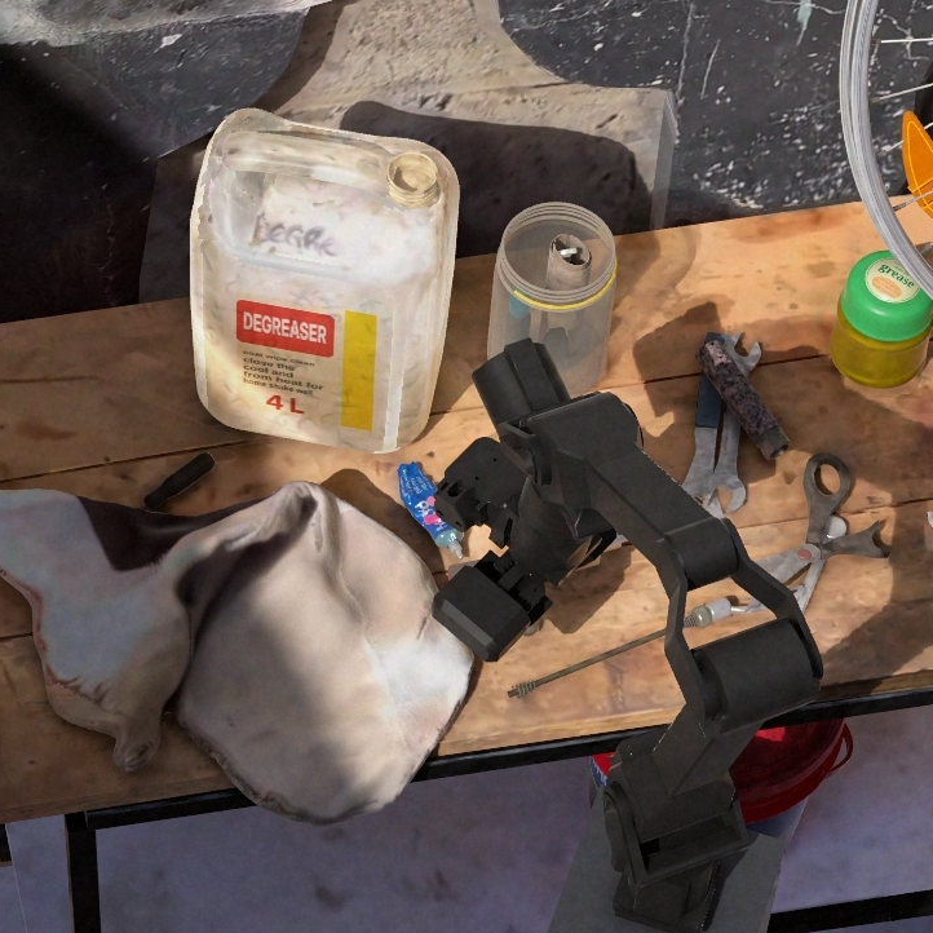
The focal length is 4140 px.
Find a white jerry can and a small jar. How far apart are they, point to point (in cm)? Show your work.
White jerry can: pixel (291, 297), depth ~ 298.1 cm
Small jar: pixel (874, 362), depth ~ 314.5 cm
Difference across the image ~ 44.6 cm
Depth difference = 314.5 - 298.1 = 16.4 cm
Distance = sqrt(difference across the image**2 + depth difference**2) = sqrt(44.6**2 + 16.4**2) = 47.5 cm
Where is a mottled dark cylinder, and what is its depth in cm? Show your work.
Position in the image: (751, 419)
Opposite edges: (704, 346), (781, 454)
Apparent span = sqrt((781 - 704)**2 + (454 - 346)**2) = 133 px
Physical span ~ 10.2 cm
Depth = focal length * physical span / apparent span = 4140 * 10.2 / 133 = 317.5 cm
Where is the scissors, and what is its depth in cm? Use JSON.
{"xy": [792, 557], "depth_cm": 306.3}
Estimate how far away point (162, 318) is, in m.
3.21
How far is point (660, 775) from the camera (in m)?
2.79
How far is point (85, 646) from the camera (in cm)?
300.5
